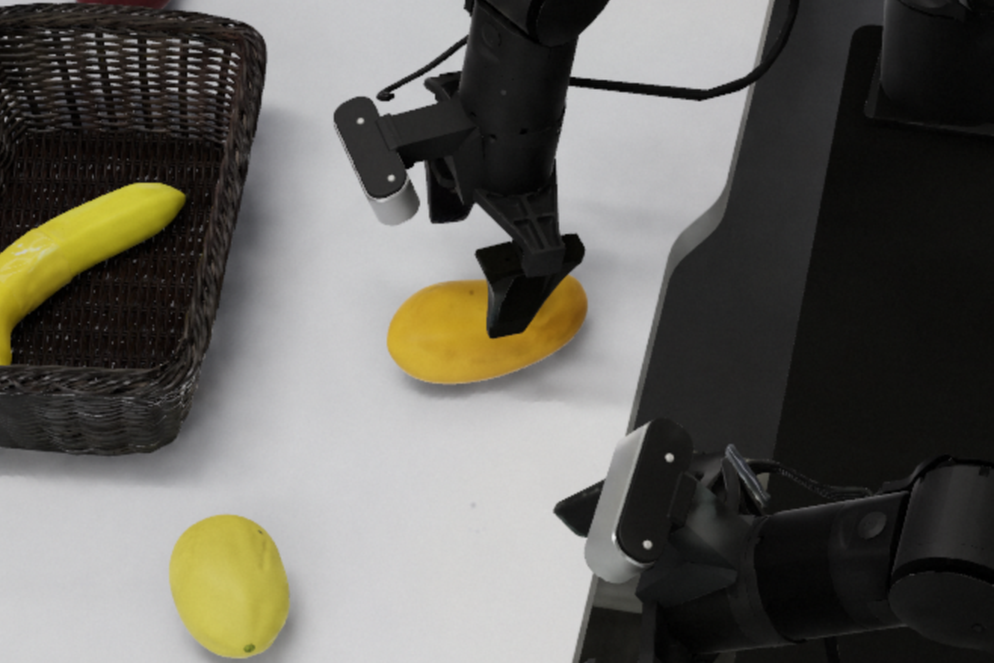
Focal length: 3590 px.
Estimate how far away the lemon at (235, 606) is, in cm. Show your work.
Actual span ≈ 8.0 cm
Opposite edges: (206, 518), (252, 655)
Apparent span = √((252 − 206)² + (655 − 518)²) = 145 px
Depth = focal length × actual span / apparent span = 3590 × 8.0 / 145 = 198.1 cm
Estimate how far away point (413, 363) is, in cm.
201.3
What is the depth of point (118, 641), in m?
1.936
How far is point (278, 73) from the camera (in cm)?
222.5
